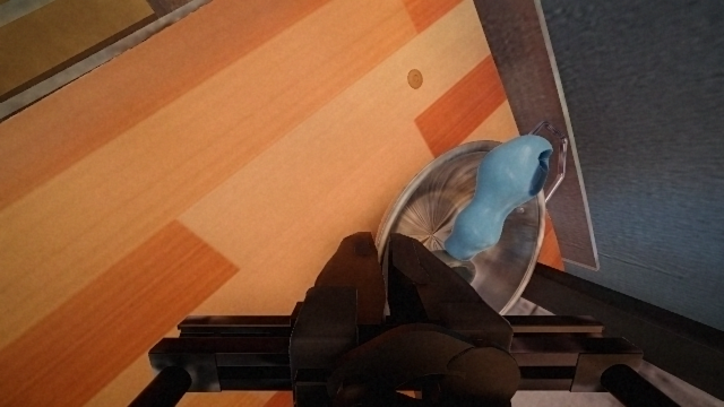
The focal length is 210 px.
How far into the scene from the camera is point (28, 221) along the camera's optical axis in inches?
2.54

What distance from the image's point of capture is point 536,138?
0.073 meters

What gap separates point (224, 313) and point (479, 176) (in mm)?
121

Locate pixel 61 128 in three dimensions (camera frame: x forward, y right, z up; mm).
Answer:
(64, -91, 23)

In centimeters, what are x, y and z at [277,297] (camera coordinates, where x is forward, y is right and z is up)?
(9.8, -3.9, -4.4)

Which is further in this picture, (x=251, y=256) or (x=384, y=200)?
(x=384, y=200)

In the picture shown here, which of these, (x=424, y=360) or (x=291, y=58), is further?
(x=291, y=58)

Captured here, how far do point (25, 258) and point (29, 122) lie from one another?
0.042 meters

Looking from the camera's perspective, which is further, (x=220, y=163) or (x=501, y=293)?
(x=501, y=293)

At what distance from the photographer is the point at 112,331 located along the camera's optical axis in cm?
7.7

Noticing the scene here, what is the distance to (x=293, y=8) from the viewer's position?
3.23 inches

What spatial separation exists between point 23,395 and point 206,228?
76 mm

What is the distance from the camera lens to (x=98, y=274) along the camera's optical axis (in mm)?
73

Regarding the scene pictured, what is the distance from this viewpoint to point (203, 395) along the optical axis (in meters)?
0.092

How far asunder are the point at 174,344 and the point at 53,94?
0.083m

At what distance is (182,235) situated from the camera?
80 millimetres

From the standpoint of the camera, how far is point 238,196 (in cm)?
8.5
